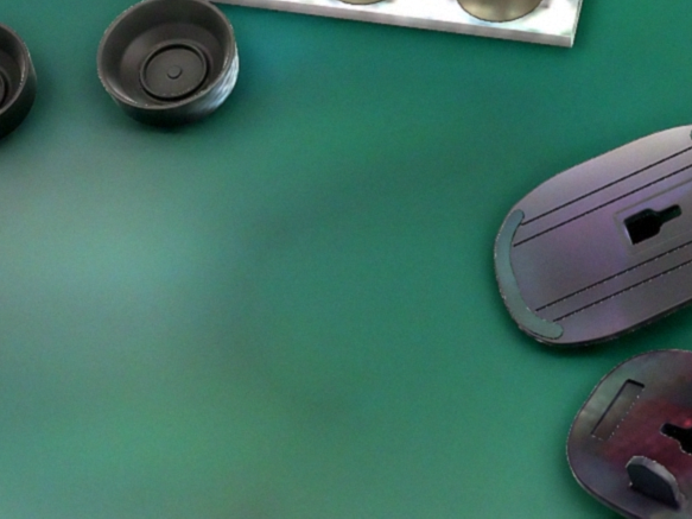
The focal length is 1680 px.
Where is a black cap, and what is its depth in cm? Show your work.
Location: (144, 70)
Endpoints: (112, 98), (229, 21)
Apparent span = sqrt((229 - 112)^2 + (98 - 21)^2) = 140 px
Real span ≈ 6.9 cm
Distance from the camera = focal length * real span / apparent span = 1680 * 6.9 / 140 = 82.8 cm
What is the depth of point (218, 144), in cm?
83.0
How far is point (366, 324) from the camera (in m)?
0.771
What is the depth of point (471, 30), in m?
0.844
